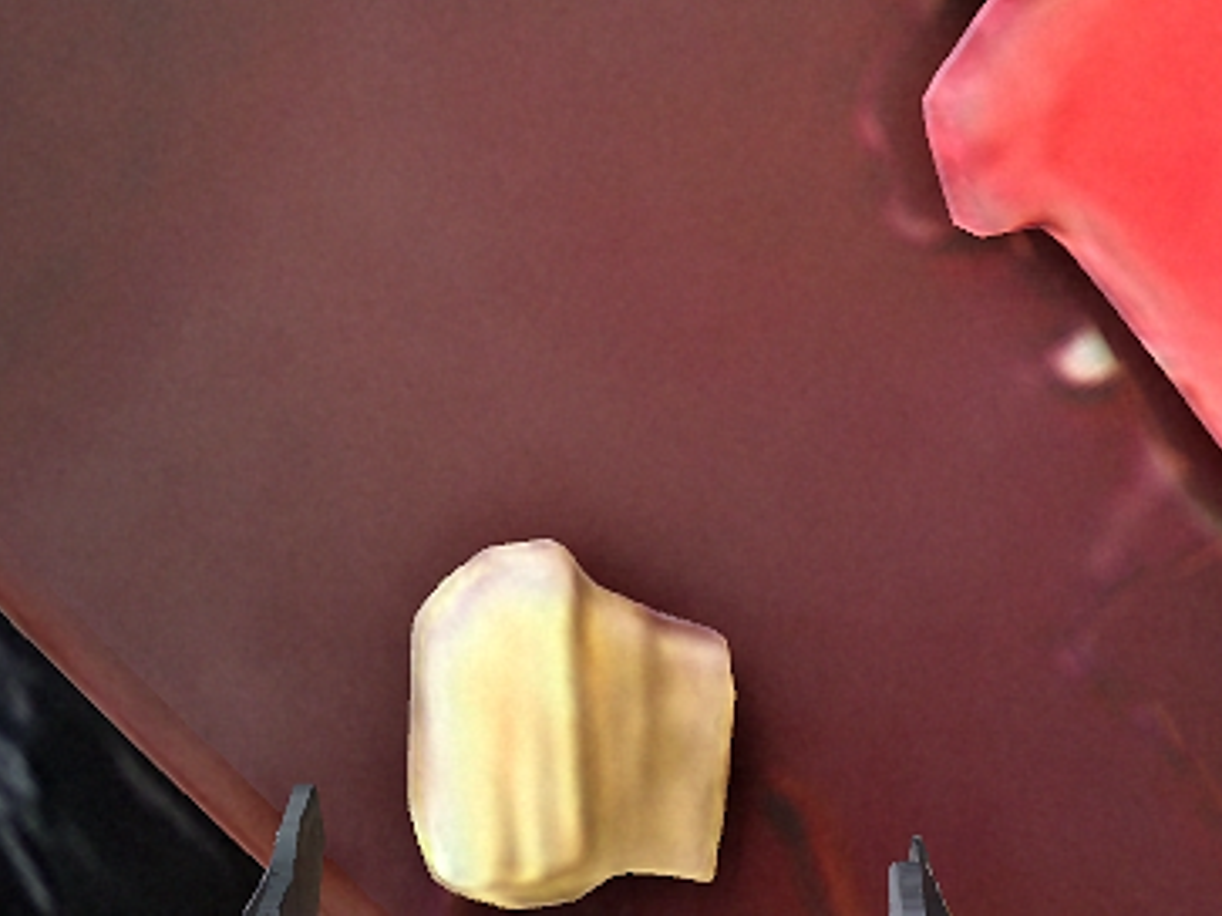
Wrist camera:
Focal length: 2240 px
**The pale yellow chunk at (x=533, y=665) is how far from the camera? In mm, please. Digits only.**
162

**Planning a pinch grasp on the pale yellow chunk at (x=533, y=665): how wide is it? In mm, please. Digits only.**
24

